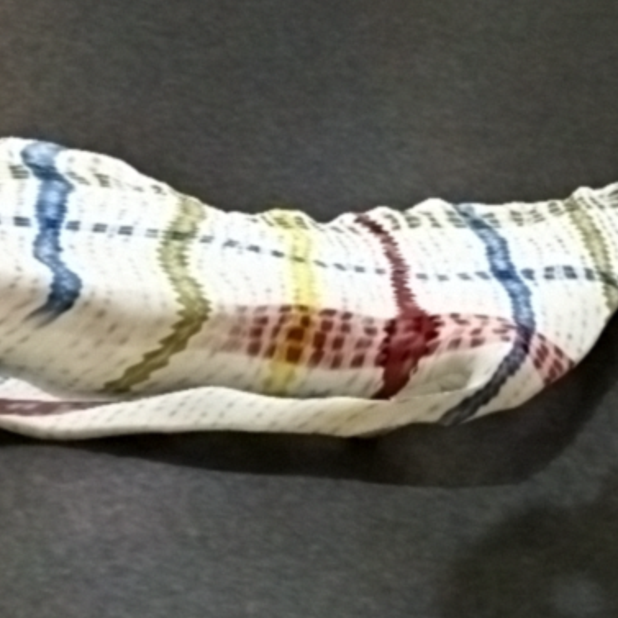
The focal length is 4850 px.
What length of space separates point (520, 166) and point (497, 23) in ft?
0.263

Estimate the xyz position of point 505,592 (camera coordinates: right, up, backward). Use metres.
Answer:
(0.048, -0.069, -1.188)

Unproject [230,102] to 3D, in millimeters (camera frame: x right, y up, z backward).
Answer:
(-22, 59, -1372)

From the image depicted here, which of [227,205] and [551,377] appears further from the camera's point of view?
[227,205]

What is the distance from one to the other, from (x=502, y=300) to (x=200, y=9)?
0.201m

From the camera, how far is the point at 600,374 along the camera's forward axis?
1.272 m

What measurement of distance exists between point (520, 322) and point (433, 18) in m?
0.204

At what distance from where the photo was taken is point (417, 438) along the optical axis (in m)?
1.240

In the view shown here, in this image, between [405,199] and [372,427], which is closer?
[372,427]

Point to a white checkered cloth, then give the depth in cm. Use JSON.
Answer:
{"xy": [395, 300], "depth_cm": 125.0}

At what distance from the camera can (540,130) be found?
137.5cm

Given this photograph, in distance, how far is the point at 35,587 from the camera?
1.172 m

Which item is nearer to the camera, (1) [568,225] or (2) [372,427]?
(2) [372,427]

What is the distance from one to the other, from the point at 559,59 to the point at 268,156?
0.108m

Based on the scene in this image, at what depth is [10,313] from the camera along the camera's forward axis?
1.238 metres

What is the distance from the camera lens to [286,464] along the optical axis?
1.225m

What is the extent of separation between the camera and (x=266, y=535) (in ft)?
3.933

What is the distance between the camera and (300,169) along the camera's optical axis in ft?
4.414
